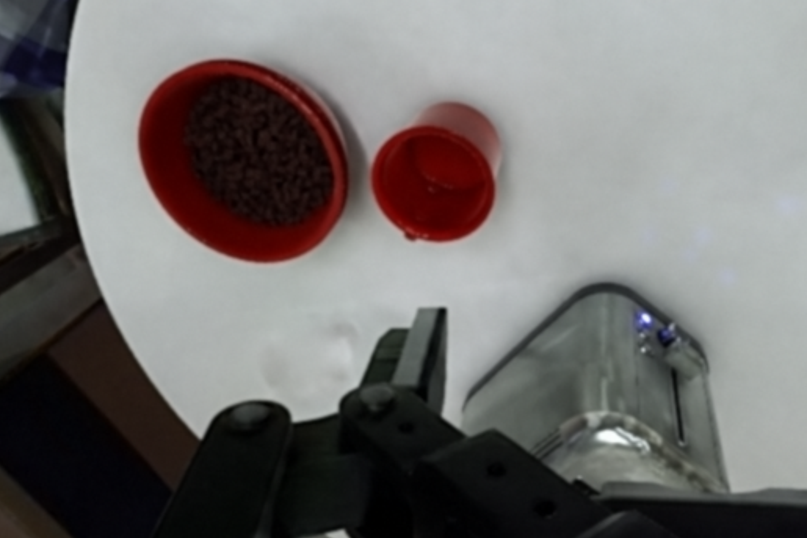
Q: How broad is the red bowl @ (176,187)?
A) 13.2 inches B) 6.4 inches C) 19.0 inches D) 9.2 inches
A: B
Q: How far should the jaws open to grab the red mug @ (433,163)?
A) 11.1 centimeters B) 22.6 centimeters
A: A
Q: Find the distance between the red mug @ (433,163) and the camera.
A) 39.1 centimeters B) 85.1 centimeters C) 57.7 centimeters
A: C
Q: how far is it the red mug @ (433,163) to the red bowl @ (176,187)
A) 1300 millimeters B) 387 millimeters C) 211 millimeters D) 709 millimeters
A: C
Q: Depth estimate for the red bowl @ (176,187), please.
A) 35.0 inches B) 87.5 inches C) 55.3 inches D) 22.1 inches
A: D
